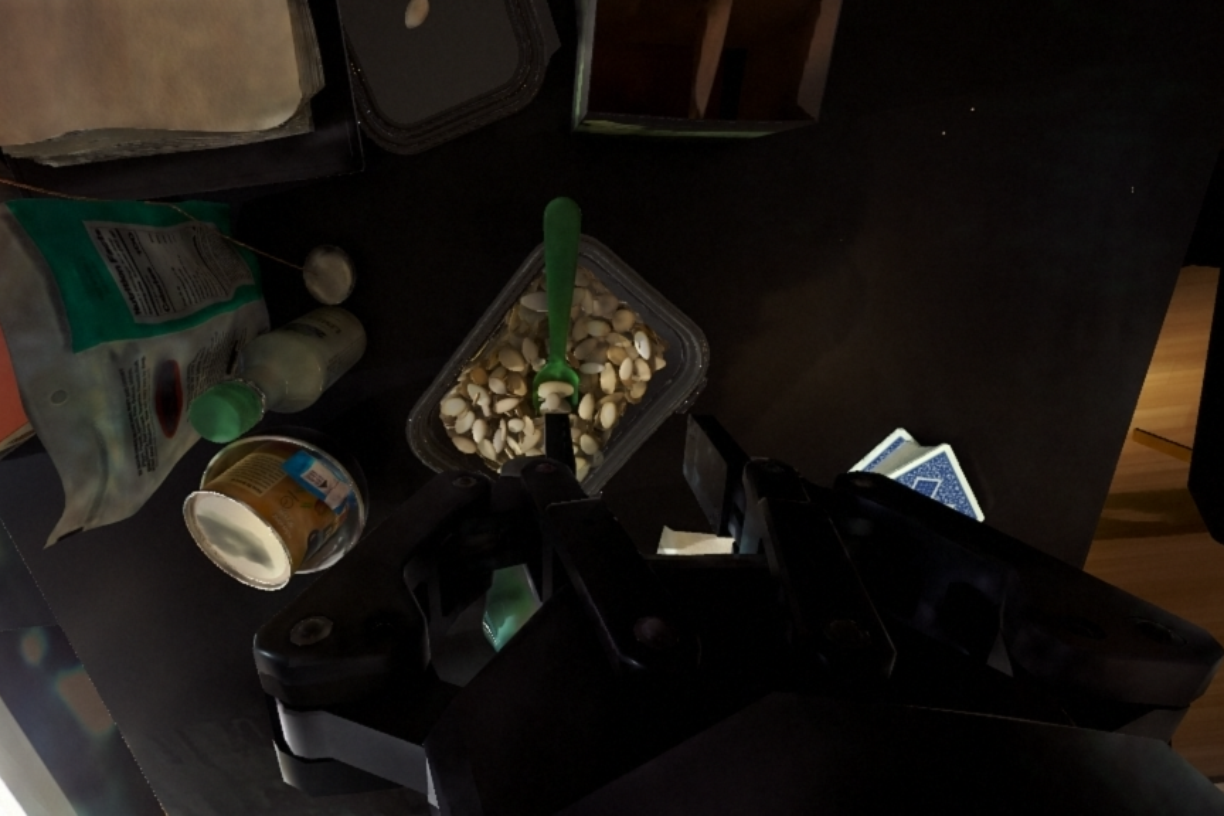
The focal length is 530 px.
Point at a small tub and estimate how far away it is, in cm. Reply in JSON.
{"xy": [303, 514], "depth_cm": 35.5}
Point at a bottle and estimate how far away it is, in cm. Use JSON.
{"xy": [302, 346], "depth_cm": 30.5}
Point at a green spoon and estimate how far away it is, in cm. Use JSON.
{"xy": [560, 241], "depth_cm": 30.7}
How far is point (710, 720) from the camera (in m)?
0.065
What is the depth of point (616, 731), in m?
0.064
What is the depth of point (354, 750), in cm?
7.4
